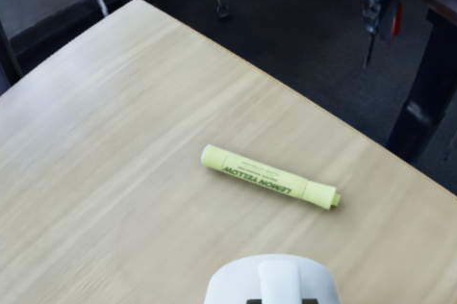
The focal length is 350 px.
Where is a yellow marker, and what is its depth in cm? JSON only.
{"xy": [221, 161], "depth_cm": 29.0}
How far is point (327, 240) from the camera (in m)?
0.266
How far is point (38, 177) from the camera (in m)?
0.300
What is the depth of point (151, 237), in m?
0.268
